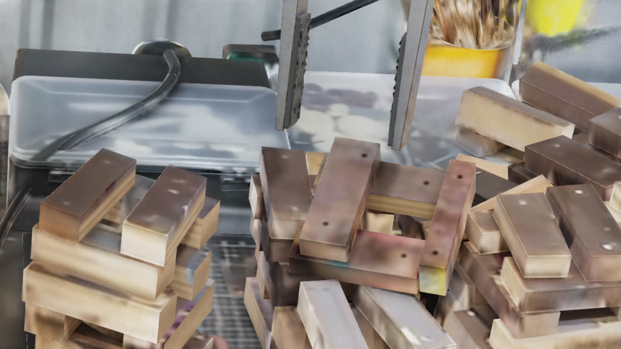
> Give the depth of the spot at pixel (309, 339) relative to the camera.
A) 140.5 cm
B) 93.7 cm
B
> Which object, the spot at pixel (406, 245) or the spot at pixel (472, 10), has more distance to the camera?
A) the spot at pixel (406, 245)
B) the spot at pixel (472, 10)
B
> Please report the distance between the lens and the spot at pixel (177, 127).
A) 17.2 cm
B) 32.1 cm
C) 60.2 cm
D) 112.9 cm
D
> How much distance separates the camera from the spot at pixel (47, 92)?
A) 200.3 cm
B) 114.5 cm
C) 65.5 cm
D) 350.3 cm
B
> how far away is the spot at pixel (309, 339) from the spot at pixel (406, 245)
A) 11.1 cm
B) 6.4 cm
B
